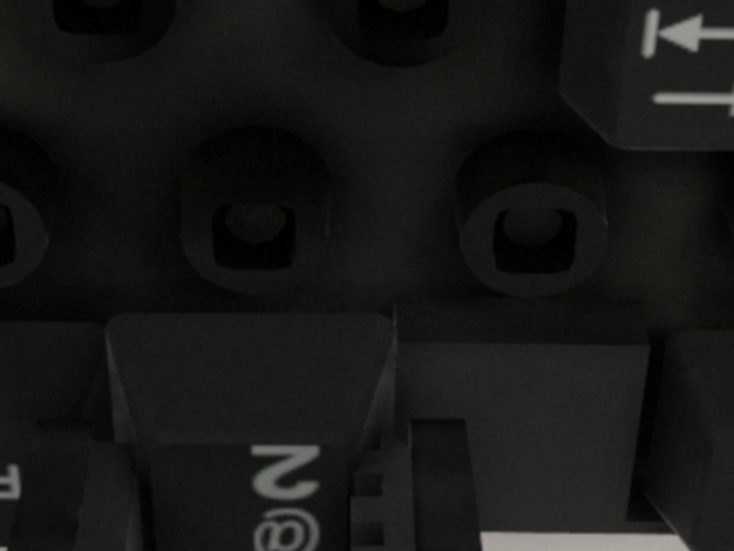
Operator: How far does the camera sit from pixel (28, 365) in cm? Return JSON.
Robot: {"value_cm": 14.6}
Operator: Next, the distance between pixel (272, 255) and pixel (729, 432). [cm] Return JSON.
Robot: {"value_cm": 3.7}
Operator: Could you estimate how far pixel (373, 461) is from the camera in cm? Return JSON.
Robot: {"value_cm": 12.3}
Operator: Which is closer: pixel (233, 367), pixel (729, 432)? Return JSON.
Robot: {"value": "pixel (233, 367)"}
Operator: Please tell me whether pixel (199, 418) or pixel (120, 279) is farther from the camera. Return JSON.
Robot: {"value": "pixel (120, 279)"}
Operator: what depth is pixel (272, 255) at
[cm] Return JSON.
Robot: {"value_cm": 14.4}
